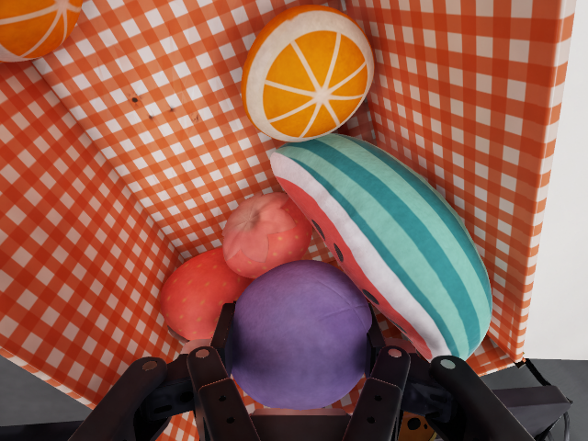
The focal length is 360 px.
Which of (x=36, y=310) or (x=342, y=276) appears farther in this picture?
(x=342, y=276)

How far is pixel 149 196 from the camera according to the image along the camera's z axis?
7.53 inches

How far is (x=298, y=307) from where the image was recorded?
5.91 inches

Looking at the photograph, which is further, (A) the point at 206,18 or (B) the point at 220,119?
(B) the point at 220,119

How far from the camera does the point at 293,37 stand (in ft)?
0.412

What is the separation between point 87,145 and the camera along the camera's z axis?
0.167m

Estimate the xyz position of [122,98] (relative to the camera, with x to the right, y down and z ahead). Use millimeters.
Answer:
(-77, -54, 161)

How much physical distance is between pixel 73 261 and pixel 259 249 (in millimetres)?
76

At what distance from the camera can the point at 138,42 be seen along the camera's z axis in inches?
5.85

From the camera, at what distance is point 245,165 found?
18.9 cm

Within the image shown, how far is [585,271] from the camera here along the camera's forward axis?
1.012 ft

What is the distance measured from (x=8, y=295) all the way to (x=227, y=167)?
10.5 centimetres

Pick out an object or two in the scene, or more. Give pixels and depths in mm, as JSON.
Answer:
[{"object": "watermelon slice plush toy", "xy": [331, 175], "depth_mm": 143}, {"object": "purple eggplant plush toy", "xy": [288, 353], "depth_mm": 147}, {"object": "strawberry plush", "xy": [251, 230], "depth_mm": 169}, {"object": "orange slice plush", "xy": [290, 73], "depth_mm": 128}]

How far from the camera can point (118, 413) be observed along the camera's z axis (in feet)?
0.368

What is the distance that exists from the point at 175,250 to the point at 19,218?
0.309 ft

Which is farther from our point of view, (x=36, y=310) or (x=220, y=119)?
(x=220, y=119)

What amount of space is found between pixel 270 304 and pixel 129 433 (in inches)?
2.65

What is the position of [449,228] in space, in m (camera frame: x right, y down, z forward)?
(0.060, 0.003, 0.138)
